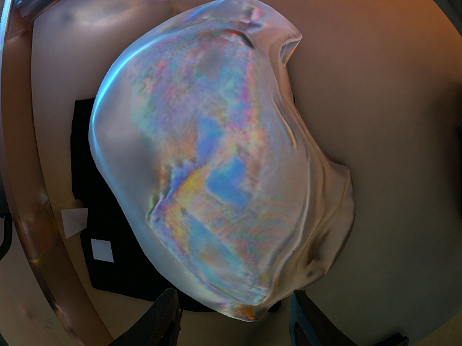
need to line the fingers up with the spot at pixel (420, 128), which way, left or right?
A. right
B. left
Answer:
A.
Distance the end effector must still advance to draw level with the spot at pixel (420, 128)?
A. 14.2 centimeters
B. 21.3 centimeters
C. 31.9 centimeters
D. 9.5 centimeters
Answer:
B.
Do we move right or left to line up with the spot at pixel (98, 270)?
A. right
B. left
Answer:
B.
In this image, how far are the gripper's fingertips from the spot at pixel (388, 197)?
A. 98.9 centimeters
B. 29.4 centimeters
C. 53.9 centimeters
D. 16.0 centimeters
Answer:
B.
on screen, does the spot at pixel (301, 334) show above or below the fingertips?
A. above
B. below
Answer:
B.
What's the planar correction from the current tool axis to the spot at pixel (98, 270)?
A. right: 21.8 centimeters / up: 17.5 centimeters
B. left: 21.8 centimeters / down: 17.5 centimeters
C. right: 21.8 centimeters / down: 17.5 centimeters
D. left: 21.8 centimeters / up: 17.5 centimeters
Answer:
B.
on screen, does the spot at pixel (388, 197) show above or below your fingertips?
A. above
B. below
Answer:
A.
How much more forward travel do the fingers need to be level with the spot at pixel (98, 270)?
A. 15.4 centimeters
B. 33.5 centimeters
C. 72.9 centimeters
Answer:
A.
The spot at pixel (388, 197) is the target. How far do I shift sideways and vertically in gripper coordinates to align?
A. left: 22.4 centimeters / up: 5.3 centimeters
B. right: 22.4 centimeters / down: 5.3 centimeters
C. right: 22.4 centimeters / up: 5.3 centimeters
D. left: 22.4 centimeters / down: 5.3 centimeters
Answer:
B.
